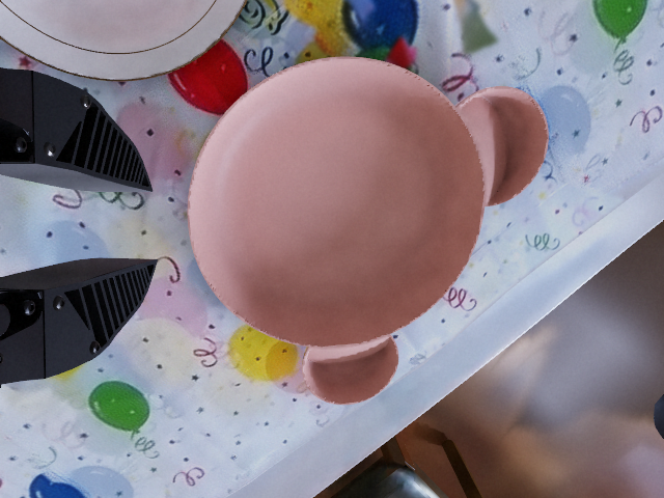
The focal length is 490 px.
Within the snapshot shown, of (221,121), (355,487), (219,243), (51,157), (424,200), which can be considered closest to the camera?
(51,157)

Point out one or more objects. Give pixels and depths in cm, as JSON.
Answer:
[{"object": "pink bear shaped plate", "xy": [342, 206], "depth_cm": 31.3}]

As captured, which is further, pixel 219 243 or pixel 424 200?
pixel 424 200

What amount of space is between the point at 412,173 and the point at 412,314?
92 millimetres

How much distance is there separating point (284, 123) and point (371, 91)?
0.054m

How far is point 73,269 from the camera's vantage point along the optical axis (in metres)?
0.153

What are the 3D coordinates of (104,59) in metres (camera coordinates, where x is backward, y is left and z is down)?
(-0.246, 0.115, -0.096)

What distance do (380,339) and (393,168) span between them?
0.364 feet

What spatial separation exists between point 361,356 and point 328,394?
35mm

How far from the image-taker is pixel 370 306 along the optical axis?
0.334 m

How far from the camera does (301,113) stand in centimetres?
28.6

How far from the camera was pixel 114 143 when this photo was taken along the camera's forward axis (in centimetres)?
15.2

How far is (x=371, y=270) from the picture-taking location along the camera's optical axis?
0.334 metres

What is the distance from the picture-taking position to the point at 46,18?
0.783ft

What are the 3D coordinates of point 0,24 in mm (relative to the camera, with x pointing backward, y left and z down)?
(-231, 157, -106)

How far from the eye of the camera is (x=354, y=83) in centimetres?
28.0

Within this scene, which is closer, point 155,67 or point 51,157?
point 51,157

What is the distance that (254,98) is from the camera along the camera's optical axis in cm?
26.1
